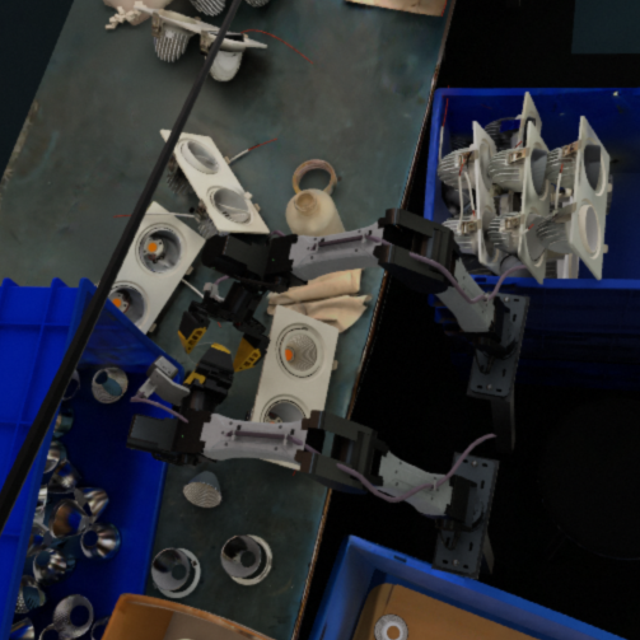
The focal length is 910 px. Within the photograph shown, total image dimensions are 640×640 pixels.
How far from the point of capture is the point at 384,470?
1.354m

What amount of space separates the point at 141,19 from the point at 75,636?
1420mm

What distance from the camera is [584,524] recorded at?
6.278 feet

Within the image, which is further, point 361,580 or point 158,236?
point 361,580

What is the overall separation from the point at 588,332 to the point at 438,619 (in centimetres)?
71.9

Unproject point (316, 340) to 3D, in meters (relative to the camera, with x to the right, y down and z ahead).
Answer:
(-0.008, 0.039, 1.746)

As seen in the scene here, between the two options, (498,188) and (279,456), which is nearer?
(279,456)

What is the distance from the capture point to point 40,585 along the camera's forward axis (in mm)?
1716

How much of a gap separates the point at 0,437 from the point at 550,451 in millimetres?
1158

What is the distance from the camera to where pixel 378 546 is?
182.1cm

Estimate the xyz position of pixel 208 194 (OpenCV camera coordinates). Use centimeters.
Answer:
(-22.9, -25.8, 186.2)

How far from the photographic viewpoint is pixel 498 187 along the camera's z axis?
6.116ft

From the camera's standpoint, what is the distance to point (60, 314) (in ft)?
4.686

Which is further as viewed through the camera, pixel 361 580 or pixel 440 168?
pixel 361 580

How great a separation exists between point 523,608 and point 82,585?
0.830 meters

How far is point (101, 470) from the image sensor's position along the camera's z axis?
1776 millimetres

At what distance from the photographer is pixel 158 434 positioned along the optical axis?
142.7cm
